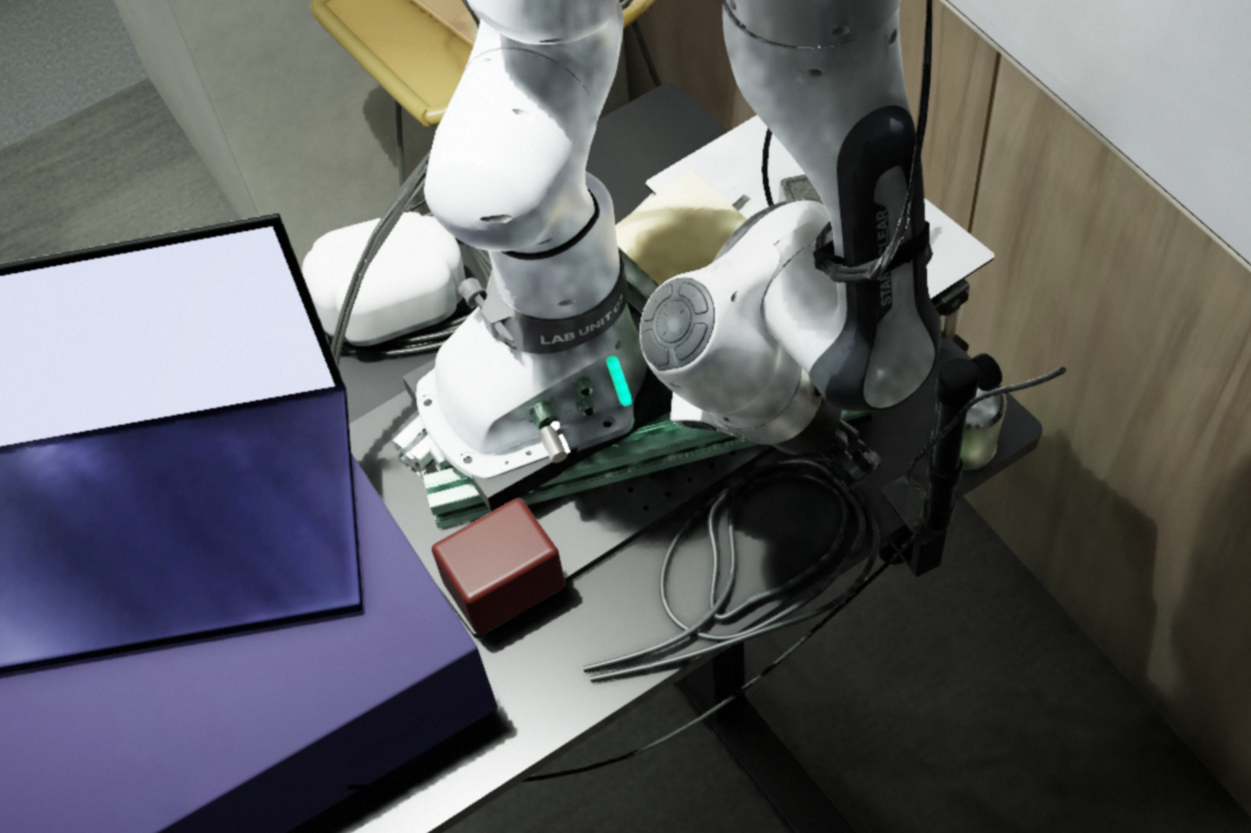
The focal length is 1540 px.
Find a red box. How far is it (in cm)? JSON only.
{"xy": [495, 584], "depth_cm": 134.0}
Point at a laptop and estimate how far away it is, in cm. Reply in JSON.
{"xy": [196, 383], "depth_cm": 137.3}
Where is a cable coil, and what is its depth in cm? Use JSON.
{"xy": [853, 493], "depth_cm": 142.8}
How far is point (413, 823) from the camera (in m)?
1.316
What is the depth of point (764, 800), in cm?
222.7
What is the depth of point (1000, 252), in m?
2.024
